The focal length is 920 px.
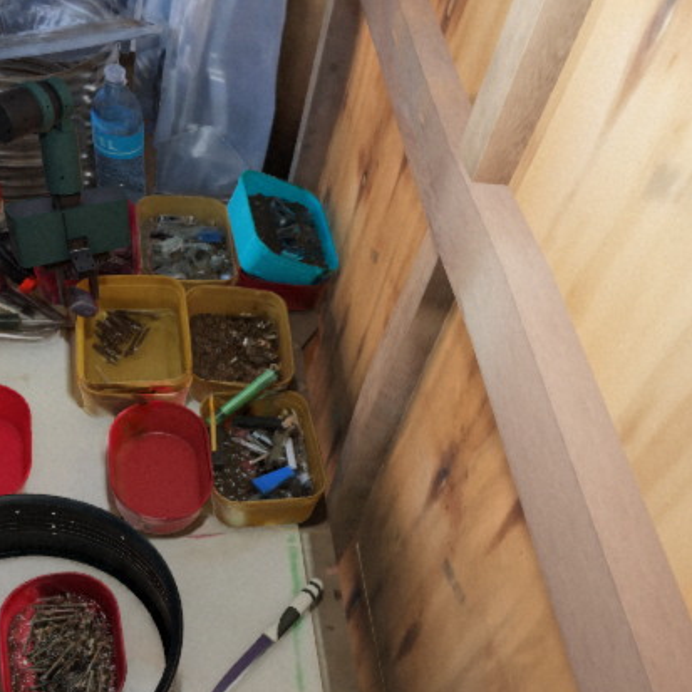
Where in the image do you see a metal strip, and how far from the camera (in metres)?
(4, 49), 1.492 metres

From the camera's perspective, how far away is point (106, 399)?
1.309 metres

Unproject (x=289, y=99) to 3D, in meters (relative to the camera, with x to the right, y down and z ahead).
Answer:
(-0.098, -0.417, 1.618)

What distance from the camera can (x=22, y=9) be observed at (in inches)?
64.09

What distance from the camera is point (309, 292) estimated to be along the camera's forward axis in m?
1.549

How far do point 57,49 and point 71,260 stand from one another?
1.448 ft

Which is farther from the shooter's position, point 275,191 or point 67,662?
point 275,191

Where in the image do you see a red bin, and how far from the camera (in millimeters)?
(15, 599), 1085 millimeters

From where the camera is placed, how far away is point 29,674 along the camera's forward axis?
1052 millimetres

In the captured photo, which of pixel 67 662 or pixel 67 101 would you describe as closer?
pixel 67 662

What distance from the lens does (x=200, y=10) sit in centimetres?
151.1

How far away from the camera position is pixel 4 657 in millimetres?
1033

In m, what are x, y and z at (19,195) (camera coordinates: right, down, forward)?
(-0.555, -0.253, 1.606)

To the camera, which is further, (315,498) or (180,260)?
(180,260)

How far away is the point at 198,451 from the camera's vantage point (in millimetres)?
1330

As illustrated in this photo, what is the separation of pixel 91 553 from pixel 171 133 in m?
0.801

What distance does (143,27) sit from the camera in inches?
63.29

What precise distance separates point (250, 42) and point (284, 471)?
0.737 m

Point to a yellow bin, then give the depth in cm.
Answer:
(277, 309), 151.3 cm

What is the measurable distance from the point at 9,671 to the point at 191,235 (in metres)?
0.796
